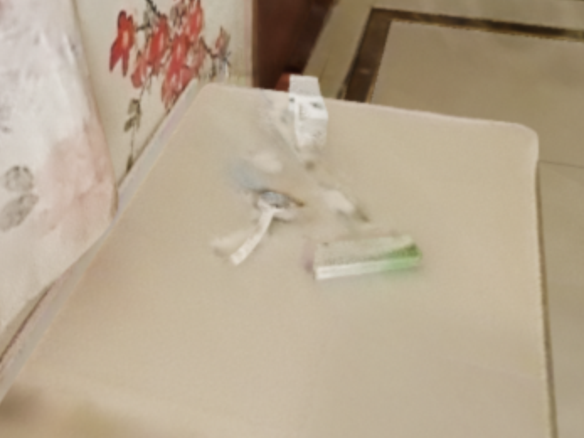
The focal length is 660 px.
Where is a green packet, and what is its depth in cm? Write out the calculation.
Pixel: (355, 253)
Endpoints: (315, 262), (418, 248)
Apparent size = sqrt((418 - 315)**2 + (262 - 248)**2) = 104 px
Real size ~ 11.1 cm
Depth = focal length * real size / apparent size = 660 * 11.1 / 104 = 70.4 cm
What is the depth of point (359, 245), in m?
0.695
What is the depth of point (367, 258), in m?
0.680
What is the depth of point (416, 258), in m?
0.686
